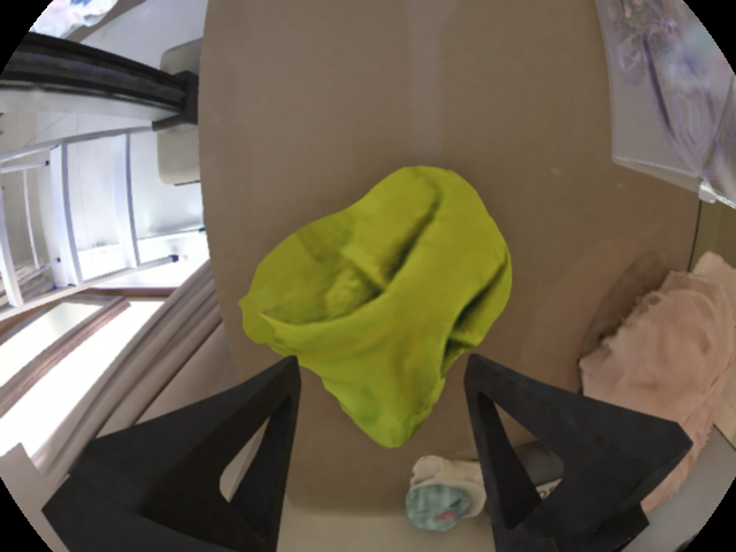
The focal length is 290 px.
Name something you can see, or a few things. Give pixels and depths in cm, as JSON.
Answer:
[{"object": "step ladder", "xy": [117, 173], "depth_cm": 66.4}, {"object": "green cloth", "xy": [398, 290], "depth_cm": 11.9}]

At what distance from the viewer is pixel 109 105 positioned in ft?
1.104

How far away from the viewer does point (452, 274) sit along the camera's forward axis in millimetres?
120

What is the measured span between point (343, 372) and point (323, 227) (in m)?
0.065

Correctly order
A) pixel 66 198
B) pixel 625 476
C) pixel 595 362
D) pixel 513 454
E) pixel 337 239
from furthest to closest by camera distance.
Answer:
pixel 66 198
pixel 595 362
pixel 337 239
pixel 513 454
pixel 625 476

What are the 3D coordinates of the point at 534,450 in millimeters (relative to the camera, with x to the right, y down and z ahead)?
(154, 162, 203)

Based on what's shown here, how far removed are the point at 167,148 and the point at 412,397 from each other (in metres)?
0.931

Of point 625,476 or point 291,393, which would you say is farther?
point 291,393

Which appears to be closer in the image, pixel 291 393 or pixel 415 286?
pixel 291 393

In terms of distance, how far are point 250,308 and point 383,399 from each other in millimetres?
78

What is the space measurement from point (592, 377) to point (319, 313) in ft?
0.641

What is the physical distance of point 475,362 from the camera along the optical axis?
90mm

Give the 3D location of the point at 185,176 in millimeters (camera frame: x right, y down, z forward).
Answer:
(-542, -296, 706)

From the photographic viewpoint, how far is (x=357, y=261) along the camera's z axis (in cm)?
10.9

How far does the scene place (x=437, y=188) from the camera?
111 mm

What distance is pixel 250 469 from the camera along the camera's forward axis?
6.8 centimetres

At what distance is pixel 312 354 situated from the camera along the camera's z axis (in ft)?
0.392

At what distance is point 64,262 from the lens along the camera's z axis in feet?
1.793
